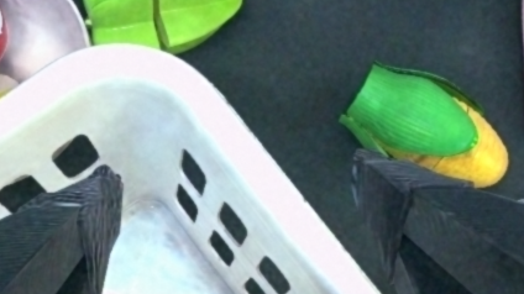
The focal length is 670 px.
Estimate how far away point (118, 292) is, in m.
0.313
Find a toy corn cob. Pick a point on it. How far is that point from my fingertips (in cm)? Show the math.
Where the fingertips would meet: at (238, 170), depth ≈ 15.2 cm
Toy corn cob: at (409, 122), depth ≈ 29.8 cm
Forward = object depth - fingertip depth = 29.8 - 15.2 = 14.6 cm
Right of the fingertips ≈ 7.8 cm
Down from the fingertips ≈ -3.1 cm
Total distance = √(forward² + right² + down²) = √(14.6² + 7.8² + (-3.1)²) = 16.8 cm
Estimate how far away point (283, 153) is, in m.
0.336
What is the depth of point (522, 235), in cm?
9.6
